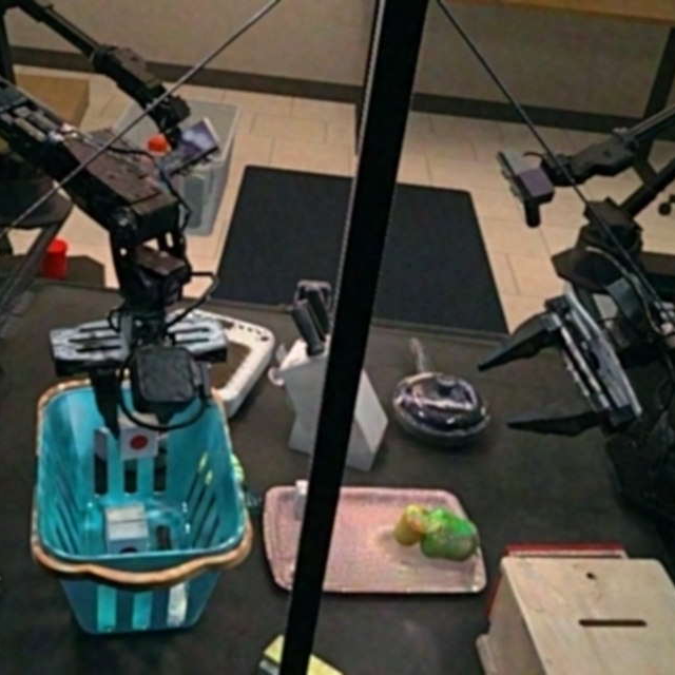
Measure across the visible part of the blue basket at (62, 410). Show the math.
True span ≈ 18.4 cm
Edge pixels: (33, 503), (247, 515)
Span in the image = √((247 - 33)² + (515 - 503)²) = 214 px
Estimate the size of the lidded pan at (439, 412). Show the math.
True span ≈ 11.4 cm
Edge pixels: (395, 402), (487, 402)
Span in the image = 487 - 395 = 92 px
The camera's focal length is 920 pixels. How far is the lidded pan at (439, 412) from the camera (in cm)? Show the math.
Depth = focal length × true span / span in the image = 920 × 11.4 / 92 = 114.0 cm
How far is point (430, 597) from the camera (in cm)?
91.8
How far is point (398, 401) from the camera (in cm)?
114.1
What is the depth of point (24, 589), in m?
0.879
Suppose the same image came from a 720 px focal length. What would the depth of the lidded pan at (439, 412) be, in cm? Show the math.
Depth = focal length × true span / span in the image = 720 × 11.4 / 92 = 89.2 cm
